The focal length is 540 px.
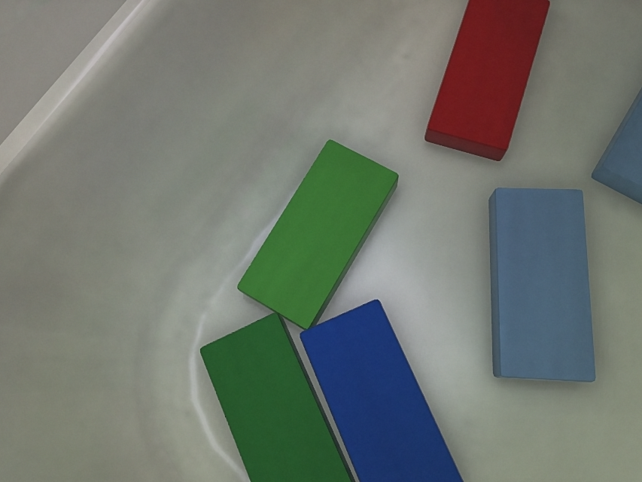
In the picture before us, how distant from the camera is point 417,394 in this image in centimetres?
11.5

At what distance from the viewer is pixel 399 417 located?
11.5cm

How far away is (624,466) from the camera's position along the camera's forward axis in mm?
116

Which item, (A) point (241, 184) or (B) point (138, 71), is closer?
(B) point (138, 71)

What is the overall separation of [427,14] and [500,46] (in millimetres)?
24

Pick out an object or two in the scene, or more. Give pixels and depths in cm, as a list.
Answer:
- green domino (318, 246): 12.5 cm
- dark blue domino (363, 361): 11.8 cm
- red domino (458, 113): 13.1 cm
- light blue domino (547, 232): 12.2 cm

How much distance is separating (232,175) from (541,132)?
0.077 meters

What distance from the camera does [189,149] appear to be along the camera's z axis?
0.357ft

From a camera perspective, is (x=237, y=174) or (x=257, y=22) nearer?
(x=257, y=22)

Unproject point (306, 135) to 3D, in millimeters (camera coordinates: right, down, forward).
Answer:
(-4, -27, 138)

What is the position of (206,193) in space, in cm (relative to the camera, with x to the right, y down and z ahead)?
(-2.6, -1.1, 12.2)

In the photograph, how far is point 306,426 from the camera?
0.379ft

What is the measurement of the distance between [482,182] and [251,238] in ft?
0.192

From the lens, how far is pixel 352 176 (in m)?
0.129

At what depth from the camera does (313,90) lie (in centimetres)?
13.5

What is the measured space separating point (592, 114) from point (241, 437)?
114 mm

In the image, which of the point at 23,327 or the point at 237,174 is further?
the point at 237,174

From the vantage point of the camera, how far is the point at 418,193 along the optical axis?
13.5 centimetres
